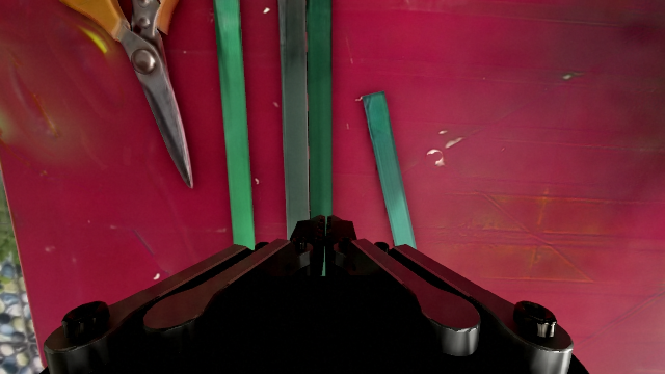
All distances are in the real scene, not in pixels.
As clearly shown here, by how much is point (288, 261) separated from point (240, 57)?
143 mm

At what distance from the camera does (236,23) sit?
0.148m

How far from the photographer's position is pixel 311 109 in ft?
0.517

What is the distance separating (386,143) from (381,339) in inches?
5.36

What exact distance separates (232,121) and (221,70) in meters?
0.033

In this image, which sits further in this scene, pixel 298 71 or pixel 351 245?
pixel 298 71

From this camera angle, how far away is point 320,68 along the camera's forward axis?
15.3 cm

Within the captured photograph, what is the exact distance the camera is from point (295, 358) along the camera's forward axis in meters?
0.040

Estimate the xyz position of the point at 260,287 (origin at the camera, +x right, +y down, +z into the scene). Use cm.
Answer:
(-1.9, 2.7, 6.1)

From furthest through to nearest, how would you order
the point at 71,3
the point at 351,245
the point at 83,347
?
the point at 71,3 > the point at 351,245 > the point at 83,347

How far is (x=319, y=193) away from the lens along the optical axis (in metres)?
0.168

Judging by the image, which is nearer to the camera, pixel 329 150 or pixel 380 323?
pixel 380 323

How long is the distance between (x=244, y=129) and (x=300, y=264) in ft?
0.379

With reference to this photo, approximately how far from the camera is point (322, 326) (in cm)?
4.7

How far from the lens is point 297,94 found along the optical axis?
0.156 m

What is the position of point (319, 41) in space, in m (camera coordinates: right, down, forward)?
(-0.009, -0.096, 0.150)

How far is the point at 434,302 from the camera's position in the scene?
45 mm
